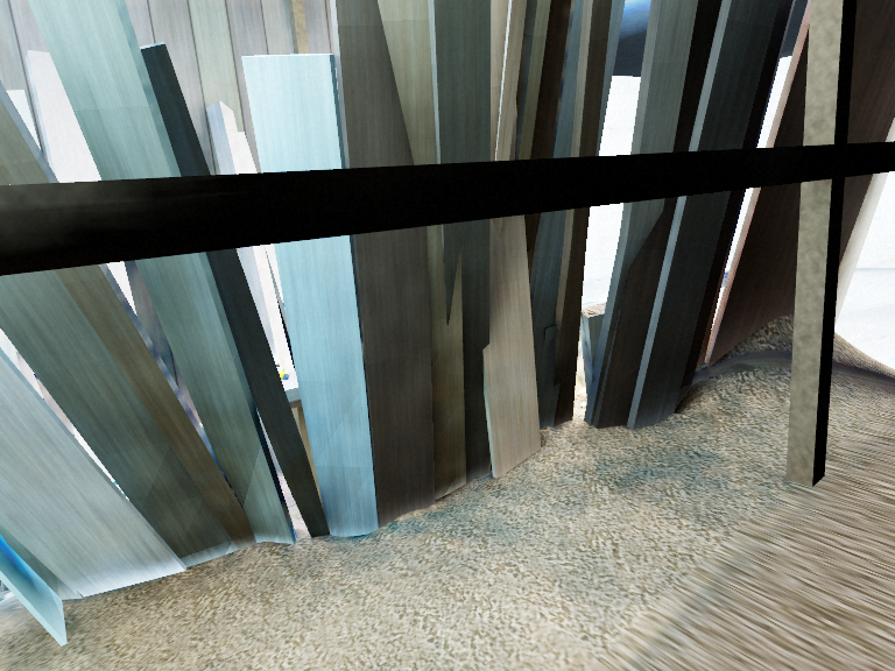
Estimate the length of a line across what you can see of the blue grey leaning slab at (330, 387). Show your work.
Actual span ≈ 20.8 cm
Endpoints: (299, 391), (367, 383)
Span in pixels = √((367 − 299)² + (391 − 383)²) = 68 px
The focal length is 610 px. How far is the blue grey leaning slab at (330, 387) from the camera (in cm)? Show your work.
Depth = focal length × actual span ÷ span in pixels = 610 × 20.8 ÷ 68 = 186.6 cm
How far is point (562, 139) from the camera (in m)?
1.77
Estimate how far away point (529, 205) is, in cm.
92.0
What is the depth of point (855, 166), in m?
1.53
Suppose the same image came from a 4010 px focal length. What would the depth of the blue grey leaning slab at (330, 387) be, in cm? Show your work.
Depth = focal length × actual span ÷ span in pixels = 4010 × 20.8 ÷ 68 = 1226.6 cm
